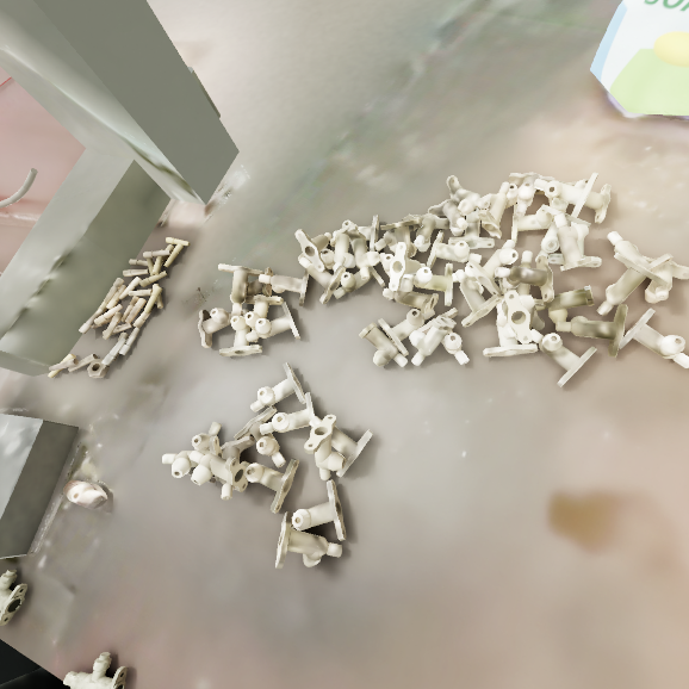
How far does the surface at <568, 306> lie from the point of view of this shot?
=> 13 inches
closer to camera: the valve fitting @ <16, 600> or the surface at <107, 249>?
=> the valve fitting @ <16, 600>
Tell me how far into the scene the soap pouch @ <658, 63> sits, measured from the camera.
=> 14 inches
